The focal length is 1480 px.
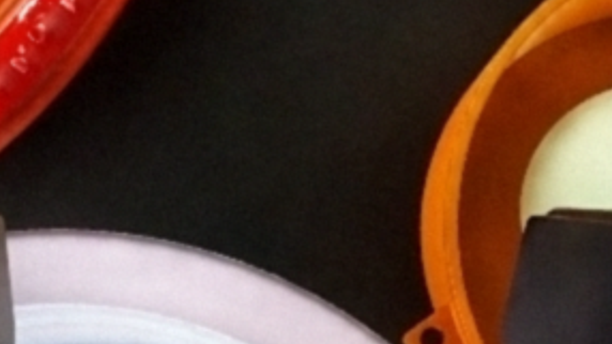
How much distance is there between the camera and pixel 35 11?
0.654 feet

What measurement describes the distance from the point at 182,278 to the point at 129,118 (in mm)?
126

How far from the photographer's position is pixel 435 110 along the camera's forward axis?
26.0cm

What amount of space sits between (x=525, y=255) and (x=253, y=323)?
0.041m

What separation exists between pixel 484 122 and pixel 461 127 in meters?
0.044

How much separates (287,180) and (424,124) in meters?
0.026

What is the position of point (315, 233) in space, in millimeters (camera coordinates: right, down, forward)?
(2, 11, 257)

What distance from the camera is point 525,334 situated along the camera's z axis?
0.313ft

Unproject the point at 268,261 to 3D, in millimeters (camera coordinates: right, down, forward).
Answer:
(-6, 16, 256)

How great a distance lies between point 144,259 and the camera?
13.1 centimetres

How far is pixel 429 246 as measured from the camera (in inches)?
9.37

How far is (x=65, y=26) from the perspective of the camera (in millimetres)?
200

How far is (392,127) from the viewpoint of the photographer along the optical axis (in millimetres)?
259

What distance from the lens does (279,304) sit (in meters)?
0.132

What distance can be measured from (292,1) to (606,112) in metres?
0.060

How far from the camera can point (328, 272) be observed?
25.6 centimetres

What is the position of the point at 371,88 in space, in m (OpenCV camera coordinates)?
(0.011, -0.014, 0.259)
